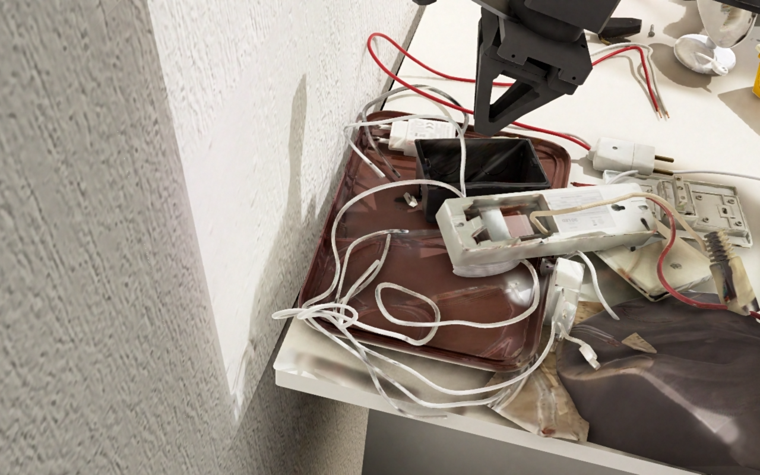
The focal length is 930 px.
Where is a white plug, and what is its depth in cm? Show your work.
Position in the image: (609, 155)
Edges: (588, 152), (673, 160)
Size in pixels = sqrt((673 - 588)**2 + (160 - 152)**2) = 85 px
Physical size ~ 7.5 cm
Distance from the camera = focal length * physical size / size in pixels = 930 * 7.5 / 85 = 82.1 cm
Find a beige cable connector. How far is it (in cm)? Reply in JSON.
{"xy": [722, 271], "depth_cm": 65.3}
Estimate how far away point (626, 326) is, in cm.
65.3
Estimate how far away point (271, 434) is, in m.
0.73
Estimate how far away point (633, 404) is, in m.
0.59
